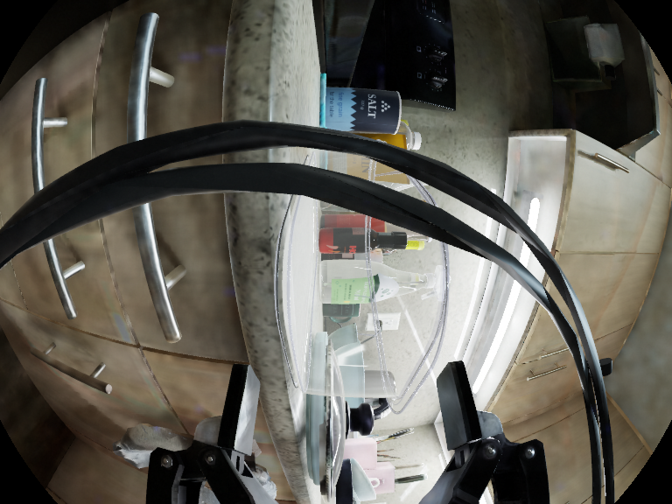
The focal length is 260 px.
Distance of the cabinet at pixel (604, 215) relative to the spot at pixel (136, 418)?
Roughly 110.8 cm in a straight line.
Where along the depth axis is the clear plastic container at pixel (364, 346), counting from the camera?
I'd estimate 9.1 cm.
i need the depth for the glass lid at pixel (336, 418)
I'd estimate 19.1 cm.
